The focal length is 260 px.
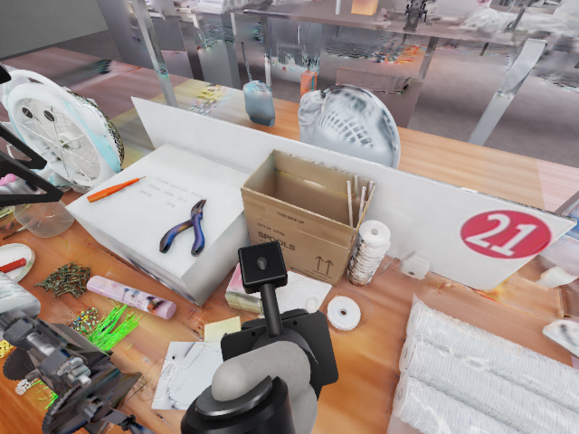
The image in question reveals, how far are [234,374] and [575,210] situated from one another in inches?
22.80

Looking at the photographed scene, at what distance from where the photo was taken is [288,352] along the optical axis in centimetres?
17.7

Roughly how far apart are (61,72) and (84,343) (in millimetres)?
1515

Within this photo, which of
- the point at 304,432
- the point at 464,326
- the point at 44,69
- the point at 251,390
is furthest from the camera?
the point at 44,69

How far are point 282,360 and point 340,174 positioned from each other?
324 millimetres

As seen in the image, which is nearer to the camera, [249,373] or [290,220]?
[249,373]

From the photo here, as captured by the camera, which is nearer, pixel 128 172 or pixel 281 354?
pixel 281 354

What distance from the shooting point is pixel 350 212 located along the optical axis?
447mm

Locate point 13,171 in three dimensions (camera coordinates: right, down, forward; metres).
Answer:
(-0.290, -0.048, 0.269)

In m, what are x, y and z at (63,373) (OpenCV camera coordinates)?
(-0.227, 0.158, 0.257)

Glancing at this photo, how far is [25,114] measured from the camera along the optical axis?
0.52m

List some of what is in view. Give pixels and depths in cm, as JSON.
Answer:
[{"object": "white box", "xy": [208, 268], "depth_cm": 43.7}, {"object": "blue handled pliers", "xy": [166, 244], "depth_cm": 40.3}, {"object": "black hand winder", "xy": [68, 344], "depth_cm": 27.3}, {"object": "brown cardboard box", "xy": [318, 194], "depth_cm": 48.1}, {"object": "white desk fan", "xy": [81, 146], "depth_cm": 59.0}]

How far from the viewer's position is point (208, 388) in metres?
0.15

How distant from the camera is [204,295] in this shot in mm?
459

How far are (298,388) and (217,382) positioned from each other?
0.204ft

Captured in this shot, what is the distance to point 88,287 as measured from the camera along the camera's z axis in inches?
18.36

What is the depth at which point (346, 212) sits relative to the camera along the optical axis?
1.557 ft

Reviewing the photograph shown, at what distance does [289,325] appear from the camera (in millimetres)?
244
